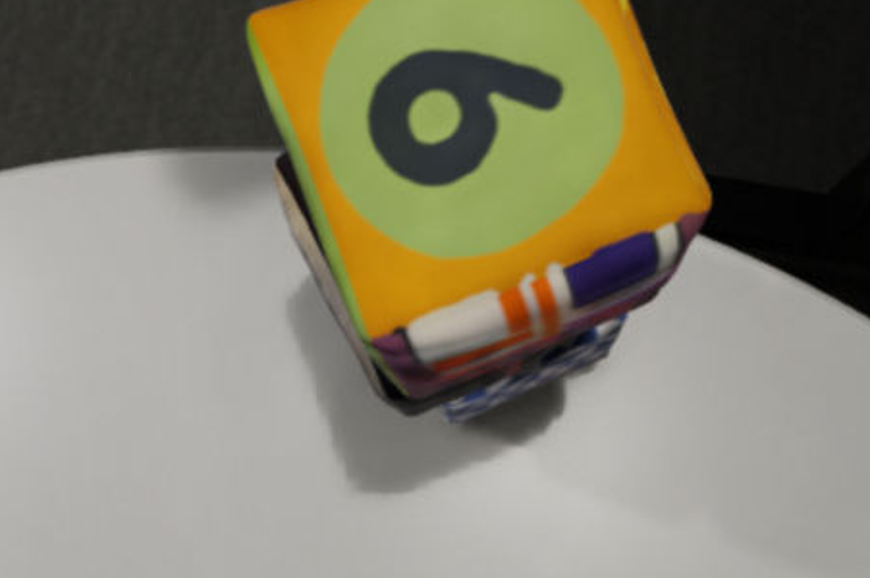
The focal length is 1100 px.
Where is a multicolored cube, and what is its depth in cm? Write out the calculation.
Pixel: (504, 95)
Edge pixels: (311, 216), (657, 77)
Size in pixels = sqrt((657 - 311)**2 + (216 - 77)**2) = 373 px
Actual size ~ 7.8 cm
Depth = focal length * actual size / size in pixels = 1100 * 7.8 / 373 = 23.0 cm
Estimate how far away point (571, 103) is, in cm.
22.9
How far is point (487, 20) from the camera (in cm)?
23.2
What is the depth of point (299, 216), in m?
0.32
